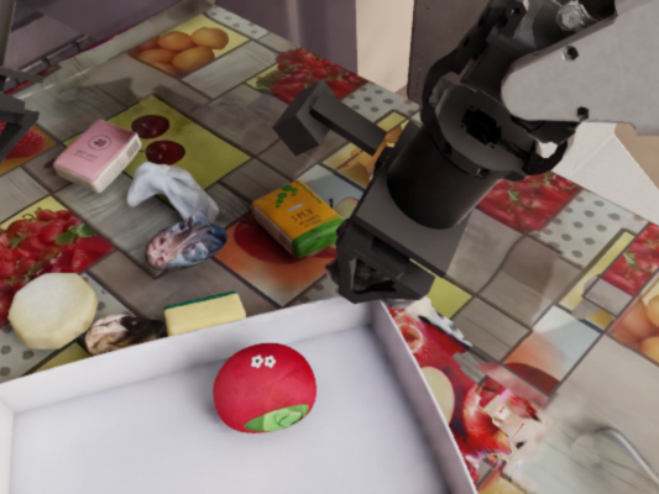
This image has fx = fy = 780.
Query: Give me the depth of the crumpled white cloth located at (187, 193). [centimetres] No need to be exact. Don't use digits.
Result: Seventy-one centimetres
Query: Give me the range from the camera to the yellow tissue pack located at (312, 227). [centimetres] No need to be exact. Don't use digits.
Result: Sixty-eight centimetres
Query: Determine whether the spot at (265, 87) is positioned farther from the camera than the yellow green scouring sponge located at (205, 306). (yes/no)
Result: Yes
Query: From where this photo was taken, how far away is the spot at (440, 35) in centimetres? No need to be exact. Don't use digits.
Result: Eighty-six centimetres
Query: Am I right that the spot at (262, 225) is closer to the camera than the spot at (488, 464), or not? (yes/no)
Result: No
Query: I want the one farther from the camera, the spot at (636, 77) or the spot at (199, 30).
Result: The spot at (199, 30)
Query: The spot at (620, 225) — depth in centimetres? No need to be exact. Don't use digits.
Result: Seventy-two centimetres
